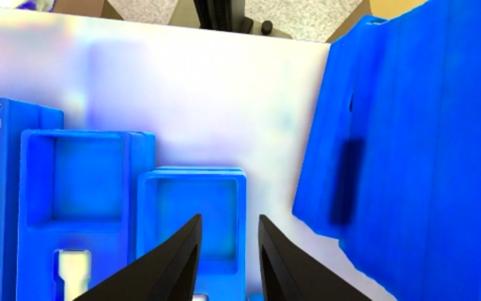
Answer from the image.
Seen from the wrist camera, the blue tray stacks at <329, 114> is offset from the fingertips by eight centimetres right.
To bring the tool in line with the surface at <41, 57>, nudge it left.
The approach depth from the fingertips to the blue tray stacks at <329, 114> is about seven centimetres.
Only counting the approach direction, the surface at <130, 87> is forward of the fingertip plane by twelve centimetres.
